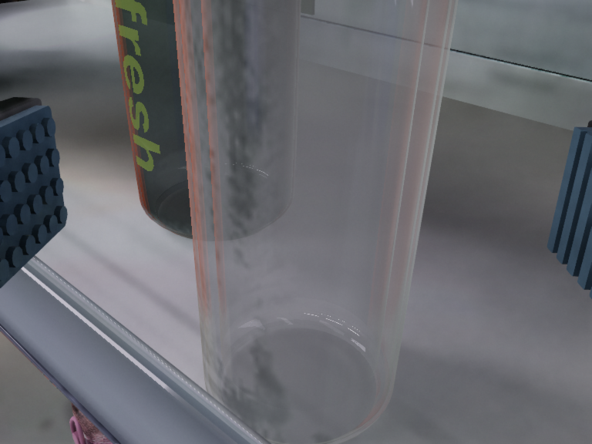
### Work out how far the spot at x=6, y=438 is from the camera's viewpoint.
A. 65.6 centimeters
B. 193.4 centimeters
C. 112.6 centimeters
A

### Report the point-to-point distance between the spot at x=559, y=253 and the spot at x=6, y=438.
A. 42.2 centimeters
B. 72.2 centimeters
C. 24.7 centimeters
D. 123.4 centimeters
B

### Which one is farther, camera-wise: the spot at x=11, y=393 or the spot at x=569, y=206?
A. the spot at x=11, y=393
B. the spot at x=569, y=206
A

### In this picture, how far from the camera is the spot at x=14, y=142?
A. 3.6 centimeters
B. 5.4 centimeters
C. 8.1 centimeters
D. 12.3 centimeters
C

